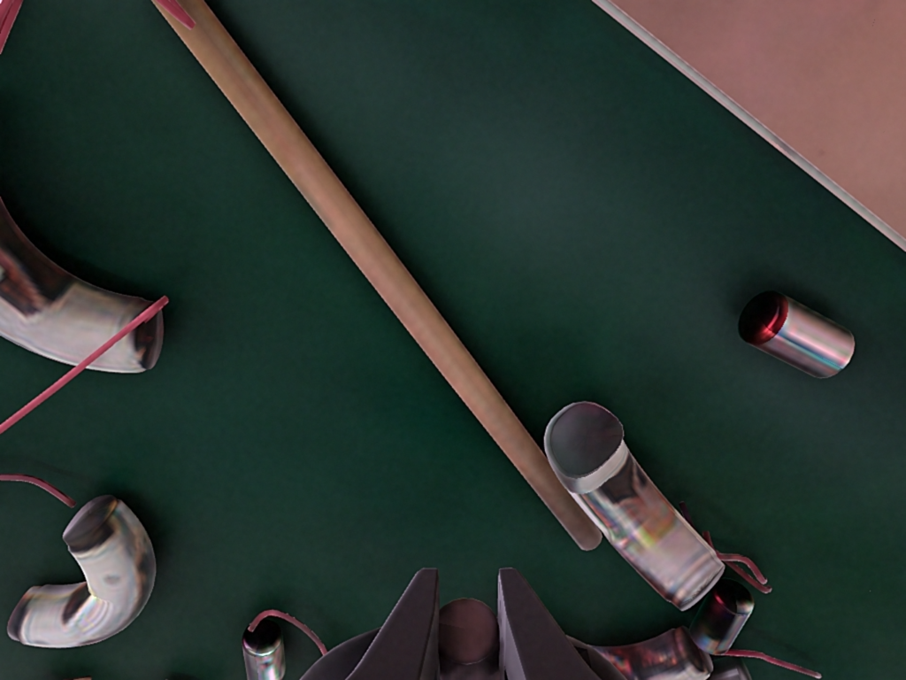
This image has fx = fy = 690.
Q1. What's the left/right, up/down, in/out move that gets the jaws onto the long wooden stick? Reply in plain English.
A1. 0.4 in to the left, 1.6 in up and 1.2 in forward in the gripper frame.

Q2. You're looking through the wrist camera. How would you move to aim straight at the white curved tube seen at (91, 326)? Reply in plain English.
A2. Needs 2.6 in to the left and 1.5 in up to point at the white curved tube seen at (91, 326).

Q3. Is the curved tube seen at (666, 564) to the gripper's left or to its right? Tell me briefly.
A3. Should be right.

